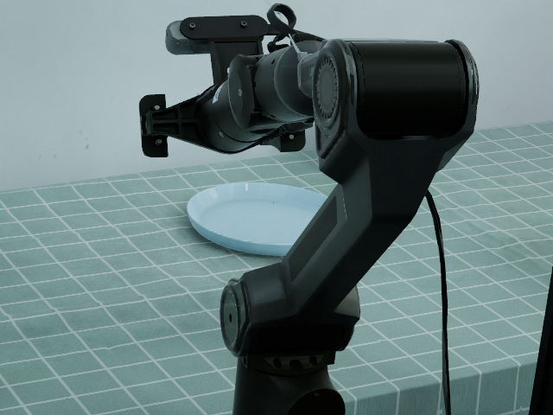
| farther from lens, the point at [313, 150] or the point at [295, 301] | The point at [313, 150]. |
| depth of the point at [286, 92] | 3.8 feet. |
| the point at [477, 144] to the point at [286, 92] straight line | 3.2 feet. |
